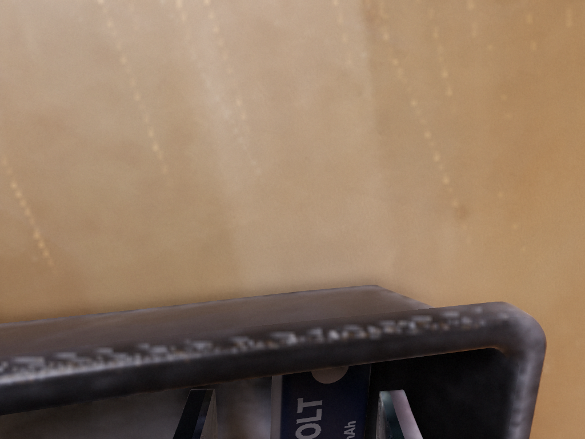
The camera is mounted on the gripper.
Which sits further from the lens, pixel (332, 393) or pixel (420, 339)? Answer: pixel (332, 393)
Which object has the greater depth, pixel (19, 377) or pixel (360, 417)? Answer: pixel (360, 417)
Is pixel (271, 382) more remote from the camera than pixel (381, 327)? (Y/N) Answer: Y
If I'm looking through this camera, how far away is pixel (50, 378), in centimetres? No need to be exact. Number only. Answer: 7
